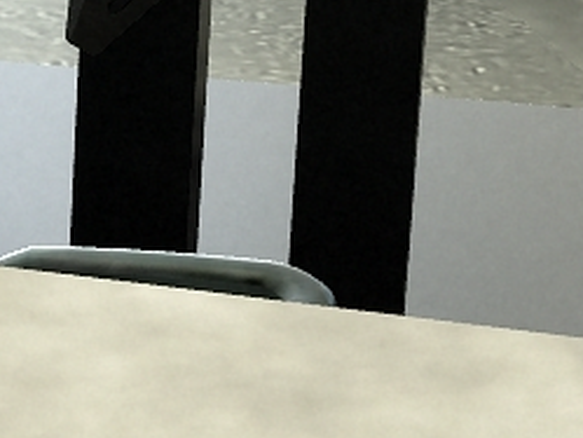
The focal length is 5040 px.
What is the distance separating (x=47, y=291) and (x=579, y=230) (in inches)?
31.76

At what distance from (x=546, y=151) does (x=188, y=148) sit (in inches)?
13.49

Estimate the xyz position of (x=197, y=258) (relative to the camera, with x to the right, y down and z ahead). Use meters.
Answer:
(-0.034, 0.014, 1.829)

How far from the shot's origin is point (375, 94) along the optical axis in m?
2.12

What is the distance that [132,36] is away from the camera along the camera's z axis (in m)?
2.12

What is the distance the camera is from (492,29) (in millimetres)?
3234

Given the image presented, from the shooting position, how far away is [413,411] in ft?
4.97

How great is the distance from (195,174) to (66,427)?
2.275ft

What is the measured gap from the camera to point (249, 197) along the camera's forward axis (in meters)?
2.37

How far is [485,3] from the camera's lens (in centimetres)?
327.3

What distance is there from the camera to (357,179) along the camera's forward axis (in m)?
2.14

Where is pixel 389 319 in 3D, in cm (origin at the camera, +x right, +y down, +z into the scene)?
(3.1, 3.1, 157.1)

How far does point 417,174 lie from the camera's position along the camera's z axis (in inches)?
94.54

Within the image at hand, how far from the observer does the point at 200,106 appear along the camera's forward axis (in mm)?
2172

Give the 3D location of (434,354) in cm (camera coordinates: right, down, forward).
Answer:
(4.4, 4.2, 155.0)

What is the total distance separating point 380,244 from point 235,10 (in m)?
1.10

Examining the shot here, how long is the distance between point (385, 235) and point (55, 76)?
379 mm
